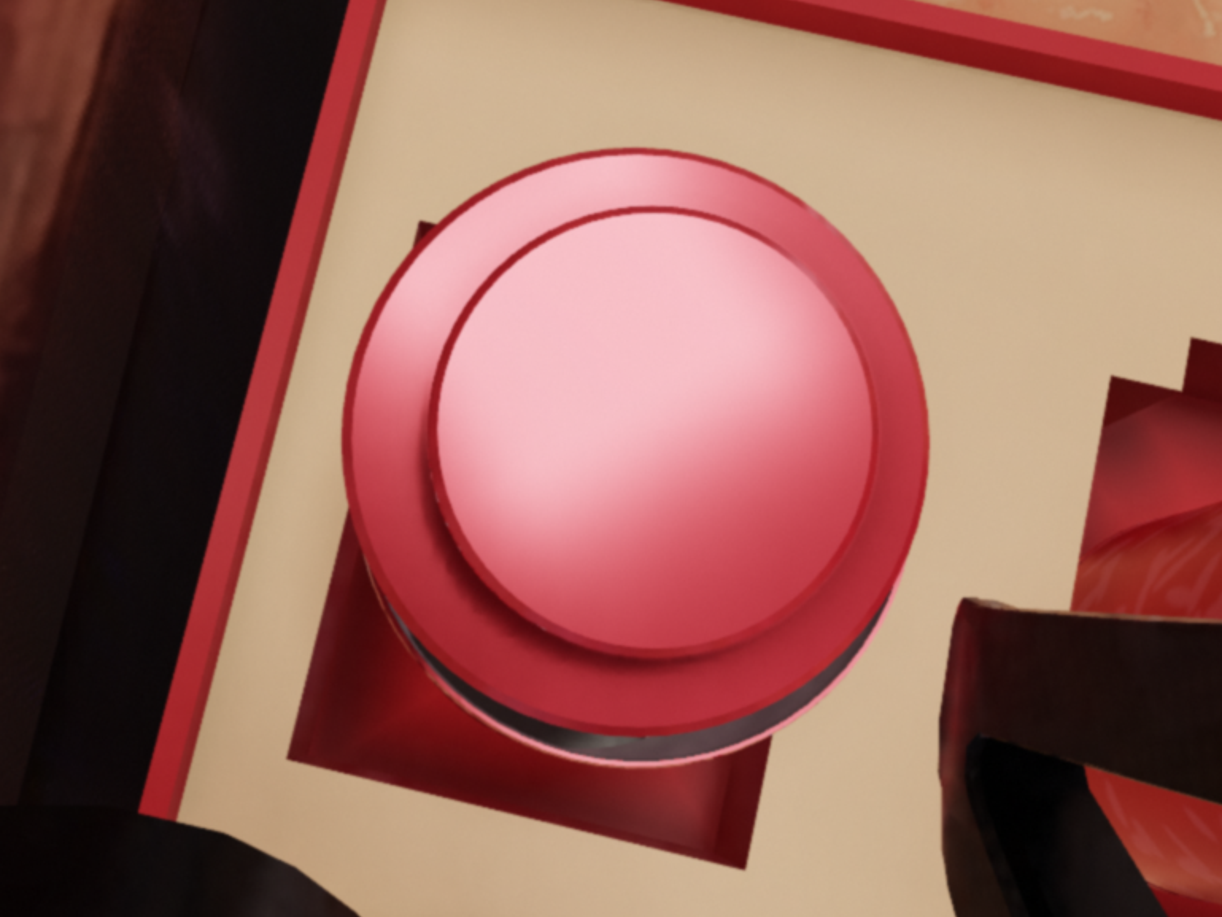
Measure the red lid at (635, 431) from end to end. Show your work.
True size ≈ 9.5 cm
Opposite edges: (635, 148), (635, 737)
Size in the image = 737 − 148 = 589 px
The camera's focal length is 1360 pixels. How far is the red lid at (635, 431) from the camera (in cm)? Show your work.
Depth = focal length × true size ÷ size in the image = 1360 × 9.5 ÷ 589 = 21.9 cm
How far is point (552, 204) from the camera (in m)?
0.218
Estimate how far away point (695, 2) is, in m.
0.319
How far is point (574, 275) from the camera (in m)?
0.203
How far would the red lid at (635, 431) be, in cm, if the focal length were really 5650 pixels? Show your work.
Depth = focal length × true size ÷ size in the image = 5650 × 9.5 ÷ 589 = 91.1 cm
